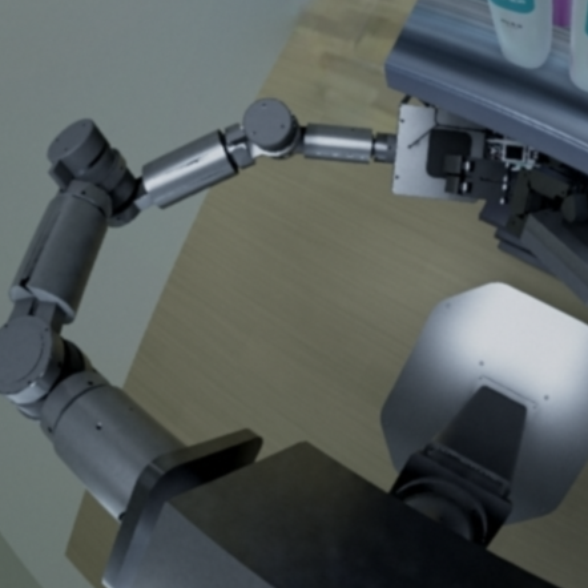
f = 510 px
Q1. Taking depth into account, what's the distance between the spot at pixel (206, 534) and the white bottle at (523, 16)? Use a full sentence.
A1. The white bottle at (523, 16) lies at a distance from the spot at pixel (206, 534) of about 41.7 cm.

Q2. How far is the spot at pixel (526, 13) located from the spot at pixel (389, 508)? Use a full sentence.
A2. The direct distance between the spot at pixel (526, 13) and the spot at pixel (389, 508) works out to 42.9 cm.

Q3. From where this photo was taken, how far away is the white bottle at (523, 16)? Use a full sentence.
A3. The white bottle at (523, 16) has a depth from the camera of 29.9 cm.

Q4. How far does the spot at pixel (411, 113) sit from the spot at pixel (290, 539)? Use a full sentence.
A4. distance from the spot at pixel (290, 539) to the spot at pixel (411, 113) is roughly 53.8 cm

Q5. Checking: how far is the spot at pixel (411, 113) from my camera right now? Use a full sentence.
A5. The distance between the lens and the spot at pixel (411, 113) is 64.3 cm.

